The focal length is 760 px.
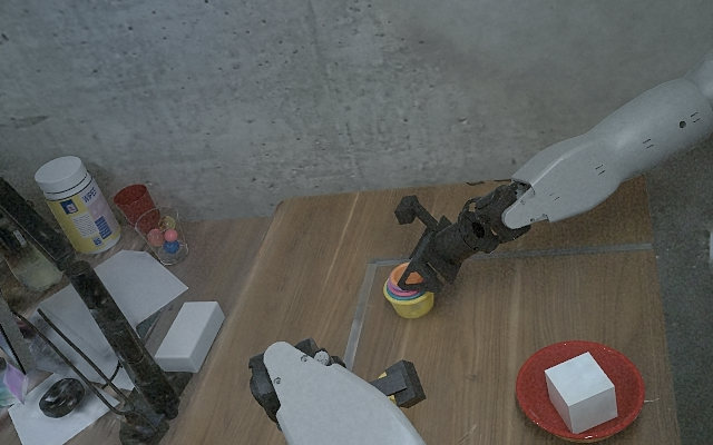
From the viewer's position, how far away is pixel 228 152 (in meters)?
1.612

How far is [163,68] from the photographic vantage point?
59.49 inches

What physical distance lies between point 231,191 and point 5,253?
19.20 inches

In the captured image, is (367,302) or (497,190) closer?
(497,190)

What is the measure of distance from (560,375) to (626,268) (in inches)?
12.08

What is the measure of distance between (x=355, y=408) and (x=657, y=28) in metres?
0.936

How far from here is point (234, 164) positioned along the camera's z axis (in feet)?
5.341

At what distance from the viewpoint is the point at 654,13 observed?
1.239 meters

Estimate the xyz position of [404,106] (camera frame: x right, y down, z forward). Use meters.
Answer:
(0.092, -0.222, 1.448)

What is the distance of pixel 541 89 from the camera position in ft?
4.482

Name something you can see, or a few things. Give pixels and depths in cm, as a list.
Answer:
- wipes canister [64, 199]: 165.1 cm
- white box [179, 346]: 135.5 cm
- white cube [570, 391]: 98.4 cm
- dark red cup [139, 196]: 170.8 cm

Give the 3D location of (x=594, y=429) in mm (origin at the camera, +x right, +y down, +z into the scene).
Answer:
(317, 277, 1010)

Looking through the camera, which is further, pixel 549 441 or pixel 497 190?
pixel 497 190

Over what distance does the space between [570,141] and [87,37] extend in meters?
0.969

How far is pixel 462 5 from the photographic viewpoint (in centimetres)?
129.8

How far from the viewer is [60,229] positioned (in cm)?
187.7

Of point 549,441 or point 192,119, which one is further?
point 192,119

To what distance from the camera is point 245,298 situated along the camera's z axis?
1.407 meters
